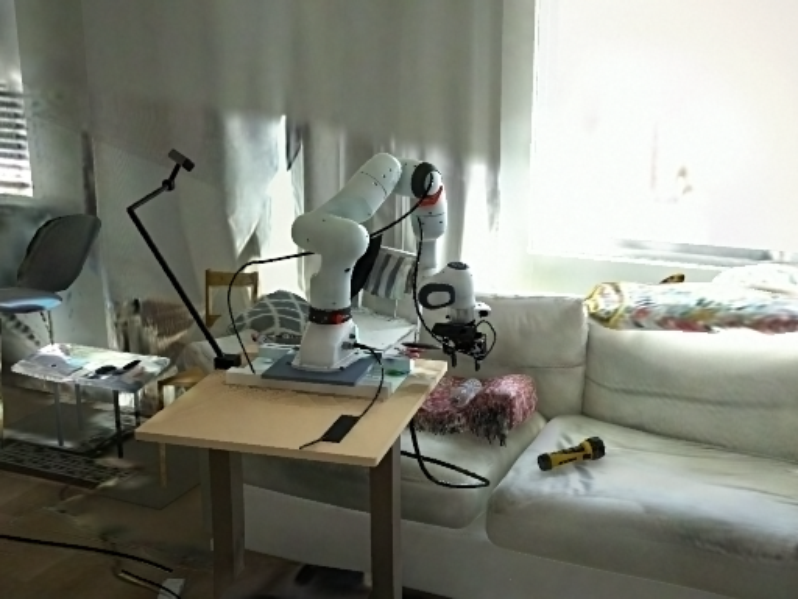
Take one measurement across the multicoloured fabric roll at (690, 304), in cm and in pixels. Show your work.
True size: about 17.9 cm
Edge pixels: (689, 338), (692, 282)
Apparent size = sqrt((692 - 689)^2 + (338 - 282)^2) = 56 px
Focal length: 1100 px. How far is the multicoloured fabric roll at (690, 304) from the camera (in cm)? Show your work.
Depth = focal length * true size / apparent size = 1100 * 17.9 / 56 = 351.6 cm
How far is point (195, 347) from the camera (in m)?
3.567
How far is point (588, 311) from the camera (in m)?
3.498
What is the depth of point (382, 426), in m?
2.670
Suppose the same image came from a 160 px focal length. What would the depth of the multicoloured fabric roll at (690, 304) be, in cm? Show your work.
Depth = focal length * true size / apparent size = 160 * 17.9 / 56 = 51.1 cm
